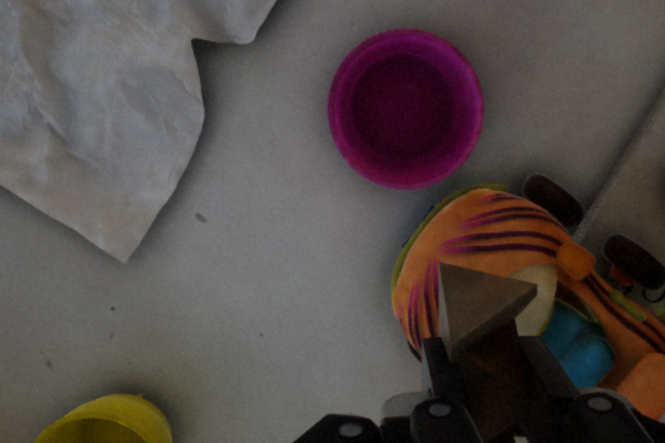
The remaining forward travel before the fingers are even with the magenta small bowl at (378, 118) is 11.8cm.
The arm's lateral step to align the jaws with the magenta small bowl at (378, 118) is 2.5cm to the left.
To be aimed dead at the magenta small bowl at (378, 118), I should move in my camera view up.
